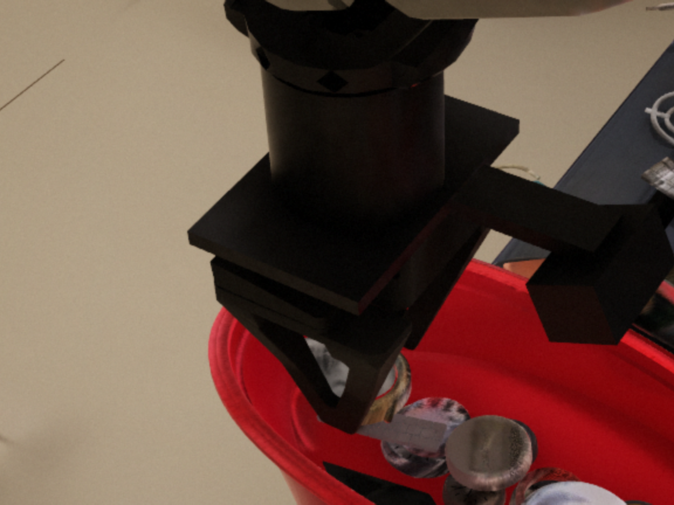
Which one is farther, camera-wise: pixel [269, 214] or the round grey disc at pixel [481, 445]?
round grey disc at pixel [481, 445]

camera to pixel [585, 441] distance pls
Measure in inches. Digits only.
24.7

Pixel [338, 111] or pixel [414, 391], farther from camera?
pixel [414, 391]

Is pixel [555, 255] at less than 10 inches from the camera? Yes or no?
No

Between pixel [632, 368] and pixel [473, 23], which is at greater depth?
pixel [632, 368]

What is the true 3D distance from the round grey disc at pixel [481, 445] to pixel [473, 23]? Measure in inches. Digits only.
7.5

Pixel [585, 441] from pixel [338, 111], distance? Measure in inches. Digits only.
8.4

